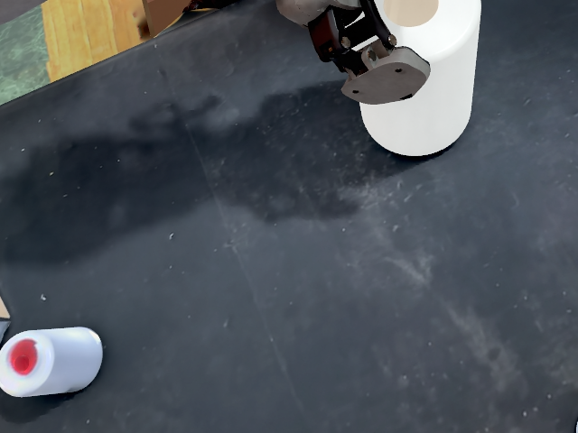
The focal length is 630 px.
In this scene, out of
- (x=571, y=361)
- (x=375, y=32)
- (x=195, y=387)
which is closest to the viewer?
(x=375, y=32)

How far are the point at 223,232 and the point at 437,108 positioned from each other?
0.738 feet

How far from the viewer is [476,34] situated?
1.512 ft

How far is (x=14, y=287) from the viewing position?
2.029ft

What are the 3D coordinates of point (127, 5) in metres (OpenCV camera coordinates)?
(-0.241, -0.315, 0.954)

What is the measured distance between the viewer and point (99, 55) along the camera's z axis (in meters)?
0.933

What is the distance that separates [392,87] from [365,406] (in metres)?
0.257

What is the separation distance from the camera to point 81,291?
0.603m

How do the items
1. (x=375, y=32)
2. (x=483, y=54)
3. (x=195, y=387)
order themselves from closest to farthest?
(x=375, y=32)
(x=195, y=387)
(x=483, y=54)

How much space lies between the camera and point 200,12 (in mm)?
683

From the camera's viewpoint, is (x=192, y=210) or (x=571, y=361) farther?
(x=192, y=210)

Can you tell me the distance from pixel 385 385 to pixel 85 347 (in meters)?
0.261

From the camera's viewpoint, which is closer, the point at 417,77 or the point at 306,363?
the point at 417,77

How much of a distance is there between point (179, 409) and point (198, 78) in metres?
0.328

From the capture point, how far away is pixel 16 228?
64.0 cm

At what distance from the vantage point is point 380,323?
537 mm

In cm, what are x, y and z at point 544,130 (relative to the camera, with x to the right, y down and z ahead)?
(22.9, -7.7, 56.4)

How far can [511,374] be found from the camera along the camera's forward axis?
50.3 cm

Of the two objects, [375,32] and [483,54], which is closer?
[375,32]

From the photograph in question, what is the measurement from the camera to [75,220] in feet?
2.065

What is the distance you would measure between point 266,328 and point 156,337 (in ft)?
0.334

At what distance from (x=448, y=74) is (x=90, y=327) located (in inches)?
15.16

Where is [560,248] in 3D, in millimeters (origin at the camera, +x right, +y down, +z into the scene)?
(228, 27, 527)
